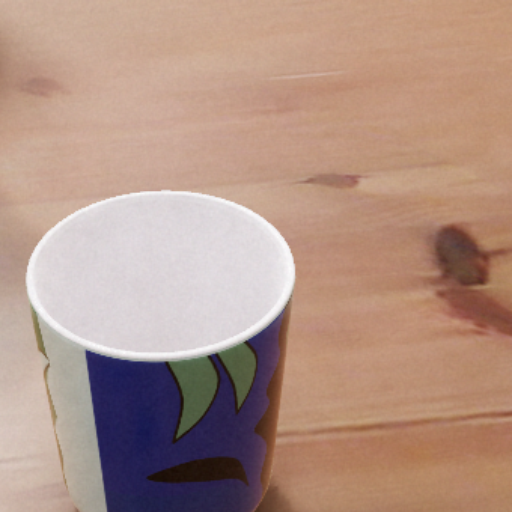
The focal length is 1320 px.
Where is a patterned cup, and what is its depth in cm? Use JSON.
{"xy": [179, 354], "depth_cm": 37.3}
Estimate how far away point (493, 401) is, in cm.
49.4
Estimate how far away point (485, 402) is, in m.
0.494
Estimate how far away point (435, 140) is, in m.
0.619
